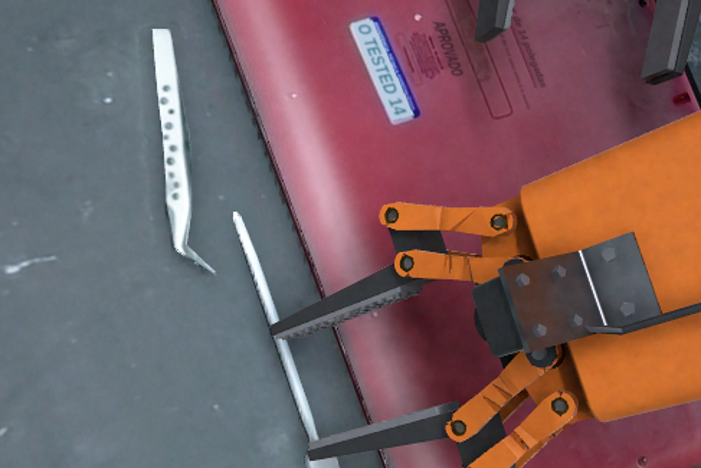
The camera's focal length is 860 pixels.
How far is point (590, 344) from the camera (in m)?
0.279
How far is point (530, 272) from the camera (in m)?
0.265
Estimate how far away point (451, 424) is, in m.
0.317
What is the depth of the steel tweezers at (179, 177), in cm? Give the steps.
True span: about 11.2 cm
Edges: (152, 34), (196, 264)
Span in the image = sqrt((196 - 152)^2 + (264 - 34)^2) = 234 px
Depth = focal length * true span / span in the image = 860 * 11.2 / 234 = 41.2 cm
